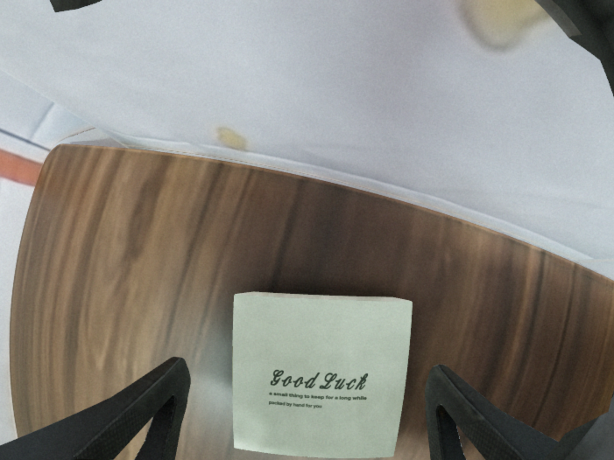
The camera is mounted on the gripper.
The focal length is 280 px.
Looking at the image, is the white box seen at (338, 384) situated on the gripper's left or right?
Right.
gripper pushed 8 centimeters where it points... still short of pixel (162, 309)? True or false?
False.
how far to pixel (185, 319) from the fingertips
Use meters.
About 0.094 meters.
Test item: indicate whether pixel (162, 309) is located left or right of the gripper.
Left.
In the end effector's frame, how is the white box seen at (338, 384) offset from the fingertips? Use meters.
0.013 meters to the right; 0.017 meters down; 0.010 meters forward.
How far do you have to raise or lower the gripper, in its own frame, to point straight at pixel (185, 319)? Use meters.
0.022 meters down.
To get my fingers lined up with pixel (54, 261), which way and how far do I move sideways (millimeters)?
209 millimeters to the left.
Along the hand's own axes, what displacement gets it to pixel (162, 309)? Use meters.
0.091 meters to the left; 0.018 meters down; 0.057 meters forward.
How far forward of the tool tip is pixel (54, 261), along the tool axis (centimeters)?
About 7.5 centimeters.
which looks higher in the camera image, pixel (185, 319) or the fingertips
Pixel (185, 319).
